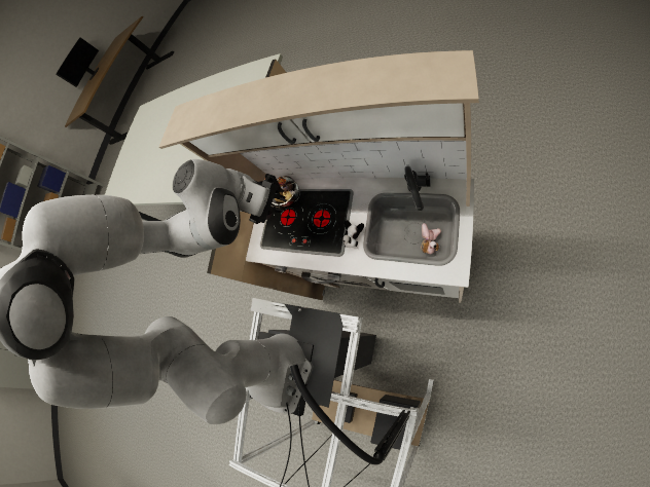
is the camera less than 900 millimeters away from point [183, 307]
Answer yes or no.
No.
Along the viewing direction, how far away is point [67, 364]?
270 millimeters.
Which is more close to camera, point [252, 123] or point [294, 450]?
Point [252, 123].
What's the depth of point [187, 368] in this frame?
456 millimeters.
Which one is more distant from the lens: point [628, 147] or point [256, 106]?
Point [628, 147].
